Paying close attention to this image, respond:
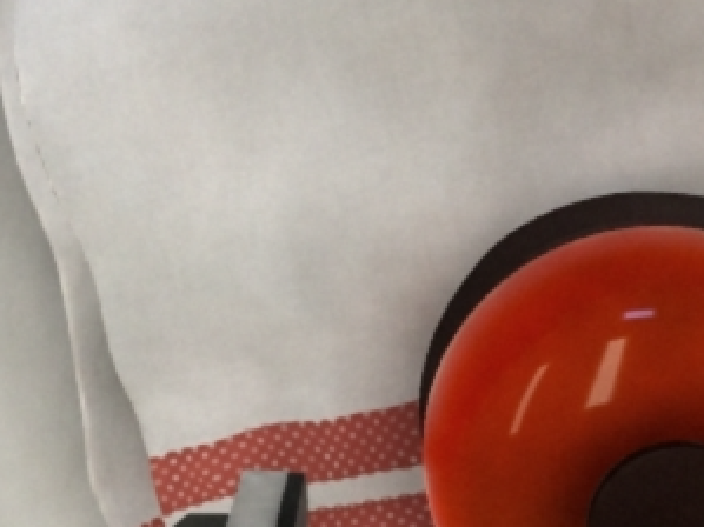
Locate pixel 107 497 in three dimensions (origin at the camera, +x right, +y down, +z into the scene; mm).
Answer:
(-38, 36, 217)

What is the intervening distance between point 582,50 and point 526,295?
3.7 centimetres

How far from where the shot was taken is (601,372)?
17.5 cm

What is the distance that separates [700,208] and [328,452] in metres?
0.066

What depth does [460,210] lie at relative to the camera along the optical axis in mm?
202

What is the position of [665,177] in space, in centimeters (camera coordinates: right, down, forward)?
(4.5, -1.2, 19.9)

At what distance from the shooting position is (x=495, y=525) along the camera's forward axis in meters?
0.182

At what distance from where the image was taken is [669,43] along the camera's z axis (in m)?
0.194

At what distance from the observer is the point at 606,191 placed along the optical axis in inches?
7.87

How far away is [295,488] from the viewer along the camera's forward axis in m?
0.144

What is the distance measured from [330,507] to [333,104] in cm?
6.2

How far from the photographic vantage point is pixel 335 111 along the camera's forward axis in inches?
7.83

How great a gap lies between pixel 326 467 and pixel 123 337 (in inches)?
1.43

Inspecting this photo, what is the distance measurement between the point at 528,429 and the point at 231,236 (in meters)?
0.054

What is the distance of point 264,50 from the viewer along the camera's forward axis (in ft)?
0.642

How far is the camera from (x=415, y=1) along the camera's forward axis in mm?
192

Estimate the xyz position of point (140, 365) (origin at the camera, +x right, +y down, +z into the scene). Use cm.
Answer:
(-3.2, 1.5, 20.9)

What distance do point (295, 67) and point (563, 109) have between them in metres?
0.039
